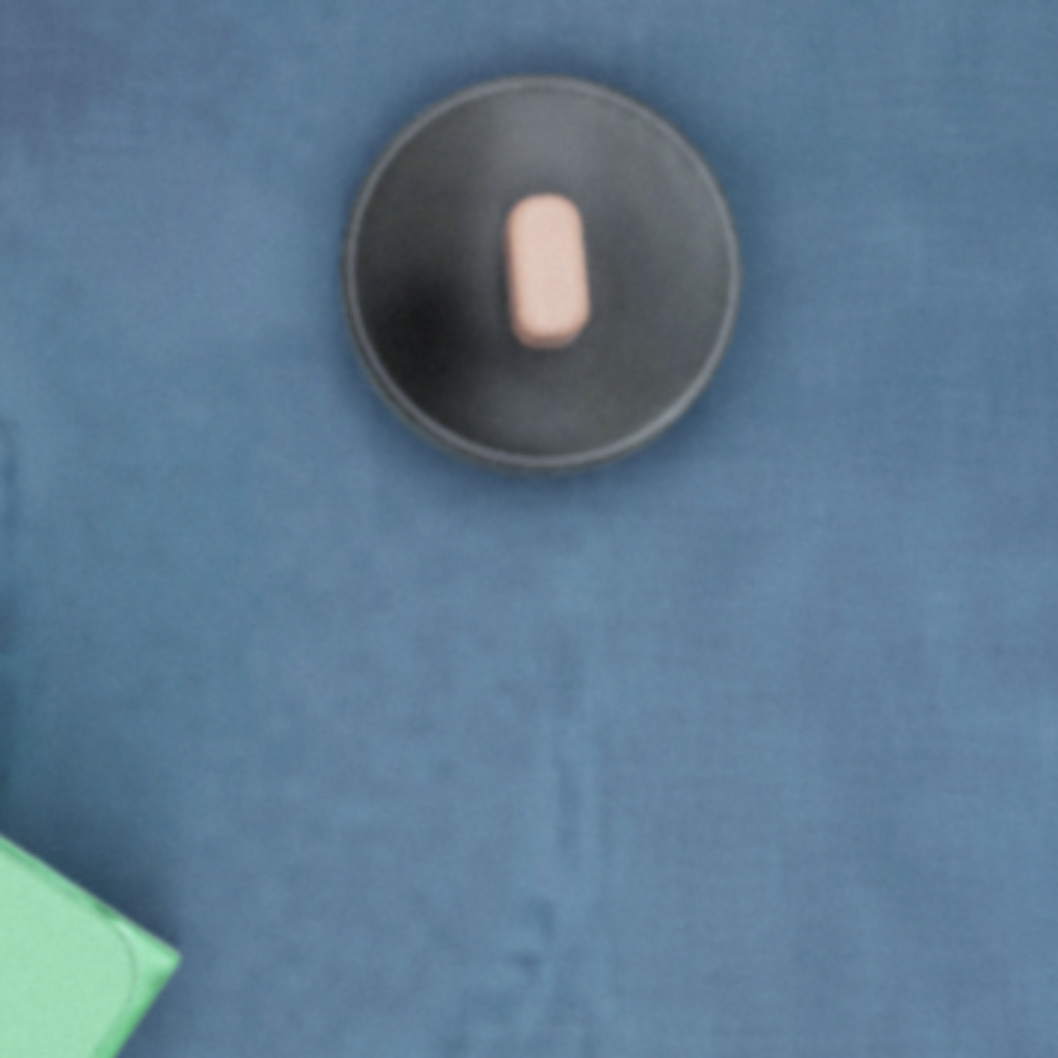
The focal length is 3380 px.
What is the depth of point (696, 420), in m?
0.49
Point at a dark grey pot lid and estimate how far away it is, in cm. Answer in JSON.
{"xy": [592, 334], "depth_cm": 48.9}
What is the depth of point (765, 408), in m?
0.49
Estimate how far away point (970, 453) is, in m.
0.49
